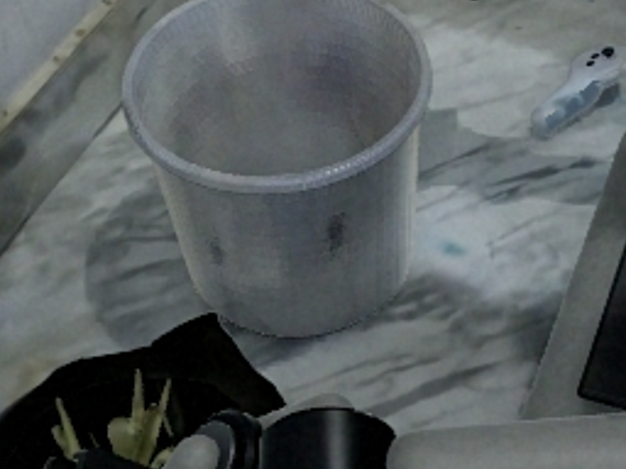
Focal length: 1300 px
Assess if the spot at pixel (223, 426) is at a larger distance from the camera than the white controller at (553, 113). Answer: nope
How far is the green plant at (123, 433) from me, looking through this camera? Answer: 1.02m
what is distance of the round plastic bin at (316, 142) to the camera Answer: 1.35m
distance camera the spot at pixel (42, 333) Answer: 1.27m
What distance separates the spot at pixel (294, 362) from the camera? Answer: 1.22m
I need to know: is the spot at pixel (20, 164) nearer the camera than the spot at pixel (363, 157) is? Answer: nope
Let me know whether the spot at pixel (125, 135) is farther from the camera than 0.67m. Answer: yep
